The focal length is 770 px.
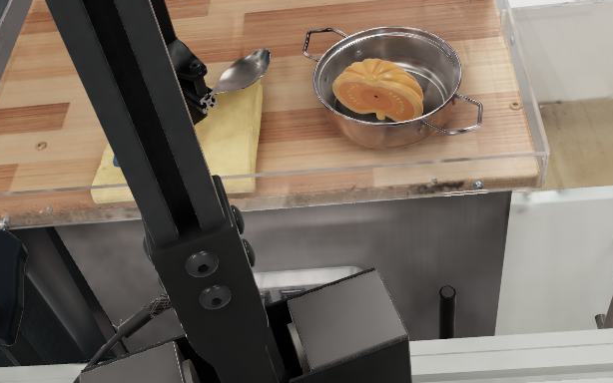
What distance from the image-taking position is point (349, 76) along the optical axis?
0.49 meters

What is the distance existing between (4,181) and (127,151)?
1.256 ft

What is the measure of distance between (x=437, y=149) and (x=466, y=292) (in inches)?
6.45

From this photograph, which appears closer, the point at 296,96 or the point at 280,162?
the point at 280,162

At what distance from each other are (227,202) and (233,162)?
28.5 centimetres

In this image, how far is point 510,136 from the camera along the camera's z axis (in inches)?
19.56

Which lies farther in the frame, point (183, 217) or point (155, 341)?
point (155, 341)

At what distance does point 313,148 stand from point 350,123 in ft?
0.11

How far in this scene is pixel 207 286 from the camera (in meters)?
0.21

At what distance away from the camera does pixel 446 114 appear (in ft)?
1.64

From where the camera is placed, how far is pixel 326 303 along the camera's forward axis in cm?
26.1

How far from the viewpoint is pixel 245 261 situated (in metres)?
0.21

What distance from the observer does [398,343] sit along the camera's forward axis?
0.25 metres

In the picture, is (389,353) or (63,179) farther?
(63,179)

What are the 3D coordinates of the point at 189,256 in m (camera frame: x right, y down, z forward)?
(-0.032, 0.018, 0.206)

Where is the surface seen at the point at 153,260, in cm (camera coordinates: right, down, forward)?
(-4.1, 1.8, 20.3)

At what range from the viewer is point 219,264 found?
21.1cm
